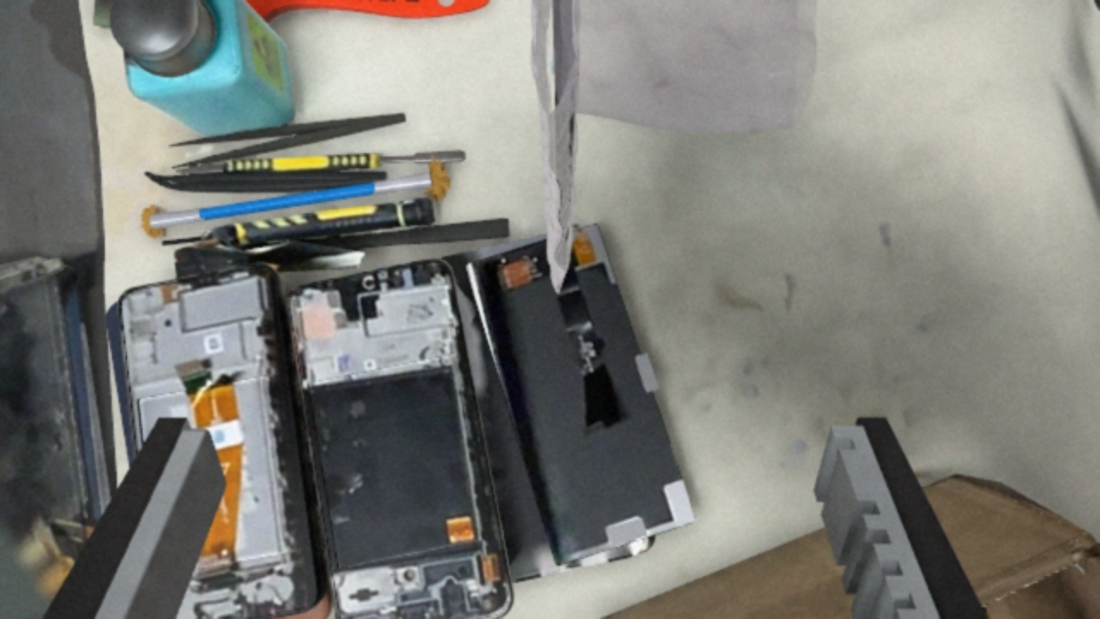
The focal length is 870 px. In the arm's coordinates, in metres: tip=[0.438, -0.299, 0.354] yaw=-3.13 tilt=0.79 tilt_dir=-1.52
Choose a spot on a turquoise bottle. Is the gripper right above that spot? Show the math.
Turquoise bottle: at (236, 81)
Spot straight below the gripper: (566, 438)
Offset right in the picture ≈ -0.139 m
Offset up in the picture ≈ 0.152 m
Picture right, in the arm's axes = (cos(yaw), sin(yaw)) = (cos(-3.13), sin(-3.13)) = (-1.000, -0.012)
Picture up, in the arm's axes = (-sin(yaw), cos(yaw)) = (0.012, -1.000)
Move = offset right * picture right + offset up * picture up = -0.139 * (-1.000, -0.012) + 0.152 * (0.012, -1.000) = (0.141, -0.150) m
Goal = tip + move = (0.438, -0.299) + (0.141, -0.150) = (0.579, -0.449) m
Distance to move = sqrt(0.141^2 + (-0.150)^2) = 0.206 m
Lined up (within 0.02 m)? 0.206 >= 0.02, so no
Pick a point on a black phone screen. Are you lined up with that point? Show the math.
Black phone screen: at (581, 334)
Spot straight below the gripper: (566, 438)
Offset right in the picture ≈ 0.008 m
Offset up in the picture ≈ 0.048 m
Picture right, in the arm's axes = (cos(yaw), sin(yaw)) = (cos(-3.13), sin(-3.13)) = (-1.000, -0.012)
Picture up, in the arm's axes = (-sin(yaw), cos(yaw)) = (0.012, -1.000)
Move = offset right * picture right + offset up * picture up = 0.008 * (-1.000, -0.012) + 0.048 * (0.012, -1.000) = (-0.007, -0.048) m
Goal = tip + move = (0.438, -0.299) + (-0.007, -0.048) = (0.431, -0.347) m
Distance to move = sqrt((-0.007)^2 + (-0.048)^2) = 0.049 m
Lined up (within 0.02 m)? 0.049 >= 0.02, so no
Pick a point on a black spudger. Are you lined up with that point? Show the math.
Black spudger: at (449, 236)
Spot straight below the gripper: (566, 438)
Offset right in the picture ≈ -0.057 m
Offset up in the picture ≈ 0.098 m
Picture right, in the arm's axes = (cos(yaw), sin(yaw)) = (cos(-3.13), sin(-3.13)) = (-1.000, -0.012)
Picture up, in the arm's axes = (-sin(yaw), cos(yaw)) = (0.012, -1.000)
Move = offset right * picture right + offset up * picture up = -0.057 * (-1.000, -0.012) + 0.098 * (0.012, -1.000) = (0.058, -0.097) m
Goal = tip + move = (0.438, -0.299) + (0.058, -0.097) = (0.496, -0.396) m
Distance to move = sqrt(0.058^2 + (-0.097)^2) = 0.113 m
Lined up (within 0.02 m)? 0.113 >= 0.02, so no
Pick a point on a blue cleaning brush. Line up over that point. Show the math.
Blue cleaning brush: at (158, 222)
Spot straight below the gripper: (566, 438)
Offset right in the picture ≈ -0.200 m
Offset up in the picture ≈ 0.105 m
Picture right, in the arm's axes = (cos(yaw), sin(yaw)) = (cos(-3.13), sin(-3.13)) = (-1.000, -0.012)
Picture up, in the arm's axes = (-sin(yaw), cos(yaw)) = (0.012, -1.000)
Move = offset right * picture right + offset up * picture up = -0.200 * (-1.000, -0.012) + 0.105 * (0.012, -1.000) = (0.201, -0.103) m
Goal = tip + move = (0.438, -0.299) + (0.201, -0.103) = (0.639, -0.402) m
Distance to move = sqrt(0.201^2 + (-0.103)^2) = 0.226 m
Lined up already (within 0.02 m)? 0.226 >= 0.02, so no
